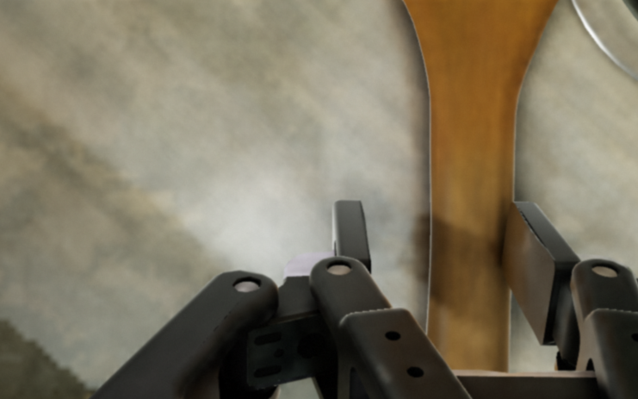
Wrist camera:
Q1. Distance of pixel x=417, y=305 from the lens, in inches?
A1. 7.5 in.

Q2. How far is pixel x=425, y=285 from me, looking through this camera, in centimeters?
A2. 18.9 cm.

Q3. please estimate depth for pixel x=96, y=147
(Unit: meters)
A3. 0.186 m.

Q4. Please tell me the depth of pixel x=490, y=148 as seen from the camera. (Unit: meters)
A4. 0.172 m.

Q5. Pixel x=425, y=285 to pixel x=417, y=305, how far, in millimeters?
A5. 7 mm.

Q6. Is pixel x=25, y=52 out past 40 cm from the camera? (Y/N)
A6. N.

